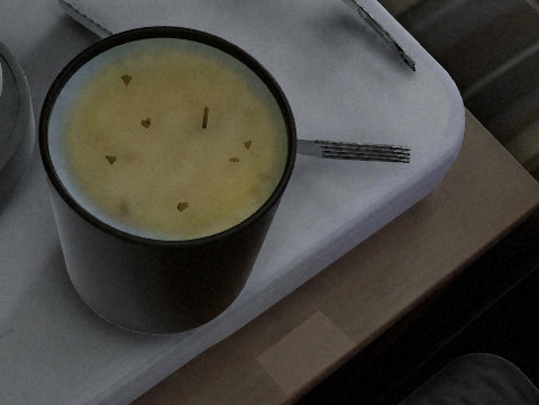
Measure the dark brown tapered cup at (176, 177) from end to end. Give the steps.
Physical size ≈ 12.0 cm
Opposite edges: (142, 27), (209, 321)
Apparent size = sqrt((209 - 142)^2 + (321 - 27)^2) = 302 px
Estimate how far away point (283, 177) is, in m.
0.26
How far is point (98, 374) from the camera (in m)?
0.32
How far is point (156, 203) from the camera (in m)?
0.26
